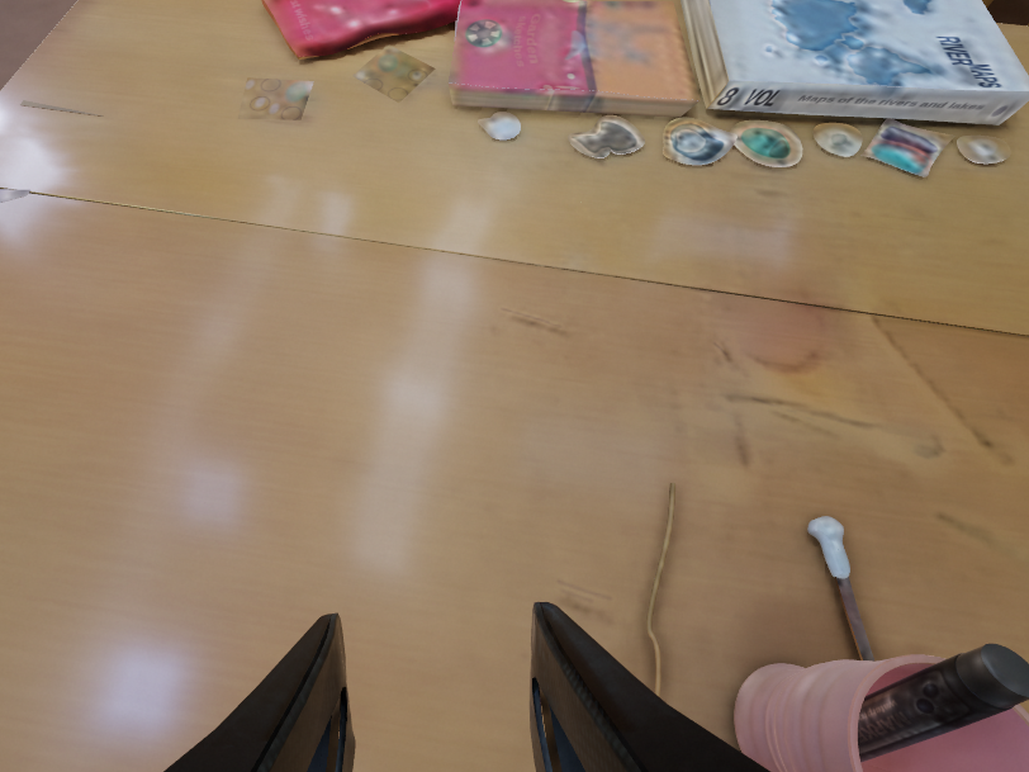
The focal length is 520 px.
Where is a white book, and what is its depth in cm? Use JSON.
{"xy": [792, 61], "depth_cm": 48.6}
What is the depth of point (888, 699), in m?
0.21
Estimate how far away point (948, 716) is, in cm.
19.3
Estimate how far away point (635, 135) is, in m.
0.49
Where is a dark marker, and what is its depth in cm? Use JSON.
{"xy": [888, 711], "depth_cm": 21.3}
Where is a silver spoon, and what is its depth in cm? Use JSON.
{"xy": [840, 563], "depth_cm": 31.1}
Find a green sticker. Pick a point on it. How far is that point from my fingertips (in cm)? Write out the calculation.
Where the fingertips would meet: at (434, 642), depth ≈ 9.4 cm
Green sticker: at (769, 141), depth ≈ 48.6 cm
Ahead = object depth - fingertip depth = 48.6 - 9.4 = 39.2 cm
Right of the fingertips ≈ 30.4 cm
Down from the fingertips ≈ -29.1 cm
Distance = sqrt(ahead^2 + right^2 + down^2) = sqrt(39.2^2 + 30.4^2 + (-29.1)^2) = 57.5 cm
